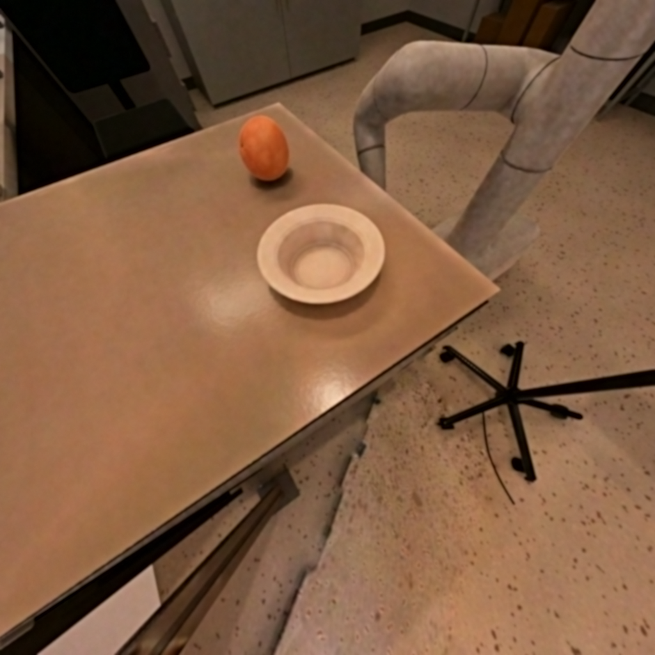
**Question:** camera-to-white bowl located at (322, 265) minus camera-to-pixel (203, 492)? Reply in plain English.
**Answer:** About 9.7cm further away.

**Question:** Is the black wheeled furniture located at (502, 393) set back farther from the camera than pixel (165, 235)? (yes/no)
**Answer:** yes

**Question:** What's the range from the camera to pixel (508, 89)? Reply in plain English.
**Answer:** Pixel (508, 89) sits about 56.4cm away.

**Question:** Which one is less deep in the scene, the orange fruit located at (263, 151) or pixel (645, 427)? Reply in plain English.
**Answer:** The orange fruit located at (263, 151).

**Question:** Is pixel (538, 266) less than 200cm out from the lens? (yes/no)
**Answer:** yes

